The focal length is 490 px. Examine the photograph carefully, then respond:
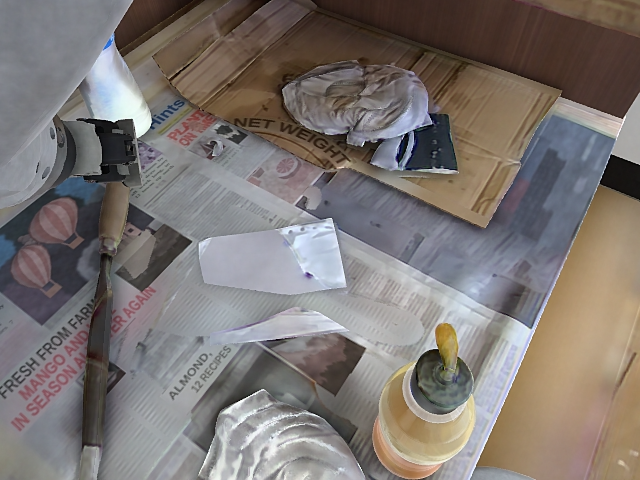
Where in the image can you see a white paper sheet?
(309, 266)

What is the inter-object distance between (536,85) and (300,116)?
0.30m

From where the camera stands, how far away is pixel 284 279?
46.8cm

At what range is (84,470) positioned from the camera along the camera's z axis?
37.1 cm

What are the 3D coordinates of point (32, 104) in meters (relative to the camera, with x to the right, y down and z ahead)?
(-0.091, -0.043, 0.154)

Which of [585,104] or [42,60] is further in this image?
[585,104]

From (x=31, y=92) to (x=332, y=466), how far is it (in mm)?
305

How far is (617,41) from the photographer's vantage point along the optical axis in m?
0.54

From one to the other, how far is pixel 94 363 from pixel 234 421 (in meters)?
0.14

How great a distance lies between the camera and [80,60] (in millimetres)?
148

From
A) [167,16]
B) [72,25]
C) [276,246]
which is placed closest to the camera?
[72,25]

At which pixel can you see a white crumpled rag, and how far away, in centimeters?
(381, 99), 57.4 centimeters

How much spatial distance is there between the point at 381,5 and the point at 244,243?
40.4 cm

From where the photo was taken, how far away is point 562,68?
59.2cm

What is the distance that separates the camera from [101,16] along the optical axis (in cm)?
14.0

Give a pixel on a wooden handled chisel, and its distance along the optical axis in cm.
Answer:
(110, 221), 47.9 cm

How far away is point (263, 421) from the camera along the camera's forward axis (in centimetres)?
36.6

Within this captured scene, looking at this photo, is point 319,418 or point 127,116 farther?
point 127,116

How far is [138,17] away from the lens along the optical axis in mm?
673

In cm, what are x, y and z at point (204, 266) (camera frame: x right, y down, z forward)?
(-11.4, 2.6, 47.9)
